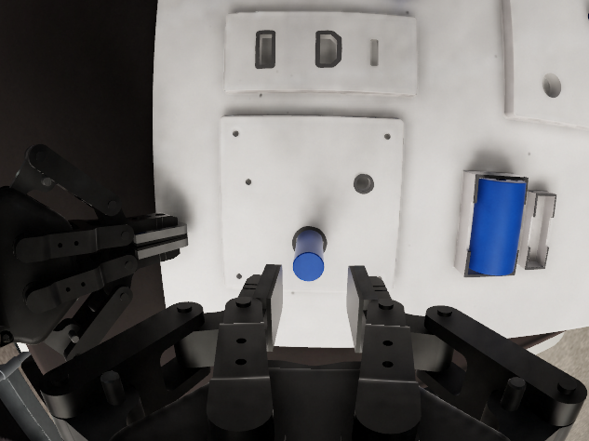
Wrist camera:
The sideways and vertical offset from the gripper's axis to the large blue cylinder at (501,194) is 10.9 cm to the right and 3.5 cm up.
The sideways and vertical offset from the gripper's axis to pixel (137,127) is 12.1 cm to the left and 7.4 cm up.
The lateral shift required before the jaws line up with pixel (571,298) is 21.3 cm to the right.
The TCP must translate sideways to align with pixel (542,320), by 18.6 cm to the right.
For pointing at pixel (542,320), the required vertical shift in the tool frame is down.
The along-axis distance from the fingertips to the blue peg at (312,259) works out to 3.2 cm.
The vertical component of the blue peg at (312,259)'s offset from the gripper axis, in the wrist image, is 0.3 cm up.
